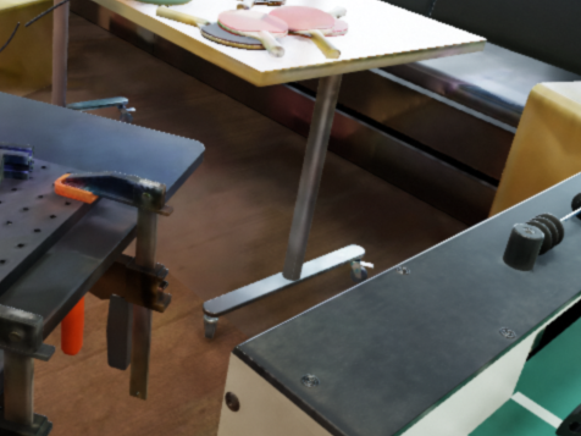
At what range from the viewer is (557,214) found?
0.757m

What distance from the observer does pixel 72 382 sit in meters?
1.617

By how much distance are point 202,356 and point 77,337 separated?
106.8cm

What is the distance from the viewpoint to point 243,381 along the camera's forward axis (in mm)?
497

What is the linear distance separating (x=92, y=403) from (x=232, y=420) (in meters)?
1.152

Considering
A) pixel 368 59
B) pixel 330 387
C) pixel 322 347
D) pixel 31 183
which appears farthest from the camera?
pixel 368 59

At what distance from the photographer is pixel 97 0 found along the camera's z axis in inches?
63.64

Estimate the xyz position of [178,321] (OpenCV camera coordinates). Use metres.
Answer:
(-0.281, 0.261, 1.864)

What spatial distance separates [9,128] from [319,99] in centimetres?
99.7

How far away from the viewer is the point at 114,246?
619mm

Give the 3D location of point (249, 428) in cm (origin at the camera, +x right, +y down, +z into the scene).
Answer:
(-2.8, 14.2, 50.5)

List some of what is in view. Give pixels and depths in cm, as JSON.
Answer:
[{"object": "red paddle", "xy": [241, 23], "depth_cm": 144.7}, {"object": "clamp", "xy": [131, 277], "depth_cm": 67.6}, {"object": "black paddle", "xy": [220, 38], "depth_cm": 138.9}]

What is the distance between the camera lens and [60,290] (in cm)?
55.6

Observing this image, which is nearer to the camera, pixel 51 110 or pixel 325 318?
pixel 325 318

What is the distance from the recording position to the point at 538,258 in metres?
0.669

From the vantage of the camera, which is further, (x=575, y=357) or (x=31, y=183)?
(x=575, y=357)

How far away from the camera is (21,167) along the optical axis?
664mm

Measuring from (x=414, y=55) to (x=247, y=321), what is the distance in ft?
2.595
